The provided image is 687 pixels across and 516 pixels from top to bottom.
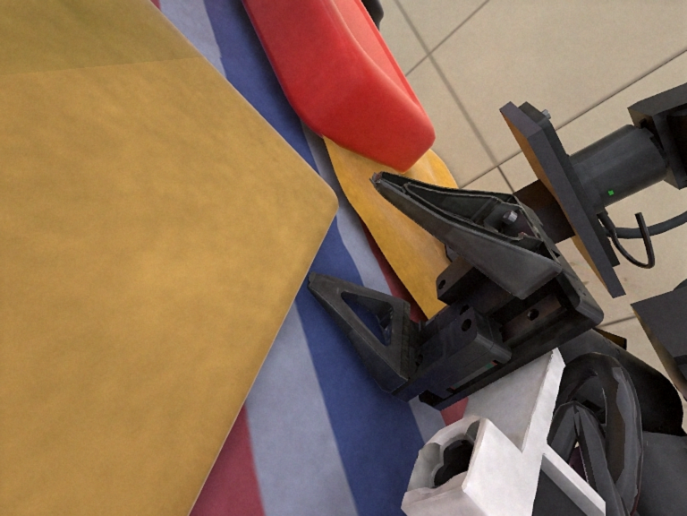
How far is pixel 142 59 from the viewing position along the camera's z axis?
12.4cm

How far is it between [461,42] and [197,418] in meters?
0.818

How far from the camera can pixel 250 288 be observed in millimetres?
111

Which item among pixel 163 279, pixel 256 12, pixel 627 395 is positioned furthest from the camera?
pixel 256 12

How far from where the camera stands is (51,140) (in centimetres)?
8.4

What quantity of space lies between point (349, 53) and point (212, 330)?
219 mm

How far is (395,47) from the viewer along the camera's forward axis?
752 millimetres

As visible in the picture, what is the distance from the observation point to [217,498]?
0.317ft

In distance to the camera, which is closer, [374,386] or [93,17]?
[93,17]

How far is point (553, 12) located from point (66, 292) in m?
0.798

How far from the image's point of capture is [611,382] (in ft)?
0.374

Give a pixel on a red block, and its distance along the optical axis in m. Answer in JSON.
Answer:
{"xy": [359, 75], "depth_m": 0.227}

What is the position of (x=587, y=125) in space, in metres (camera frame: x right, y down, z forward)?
(0.409, -0.222, 0.505)

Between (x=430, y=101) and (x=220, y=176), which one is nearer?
(x=220, y=176)

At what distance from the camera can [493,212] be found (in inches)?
5.82

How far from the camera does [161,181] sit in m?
0.104

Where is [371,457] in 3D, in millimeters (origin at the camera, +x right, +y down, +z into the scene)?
(14, 101, 152)

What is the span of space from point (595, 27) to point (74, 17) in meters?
0.726
